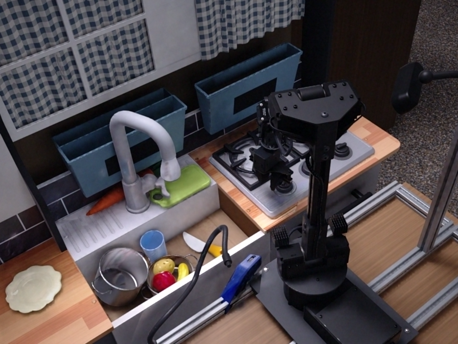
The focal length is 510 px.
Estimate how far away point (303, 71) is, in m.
1.197
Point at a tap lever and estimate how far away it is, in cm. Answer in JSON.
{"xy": [151, 185], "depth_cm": 100.0}
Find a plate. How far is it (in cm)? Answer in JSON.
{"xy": [31, 285], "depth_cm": 90.8}
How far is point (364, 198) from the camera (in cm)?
108.3
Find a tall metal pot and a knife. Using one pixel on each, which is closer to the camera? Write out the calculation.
Tall metal pot: pixel (113, 288), depth ≈ 91.6 cm
Knife: pixel (191, 240), depth ≈ 106.2 cm
Depths: 91.6 < 106.2
Closer: tall metal pot
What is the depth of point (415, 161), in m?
1.808
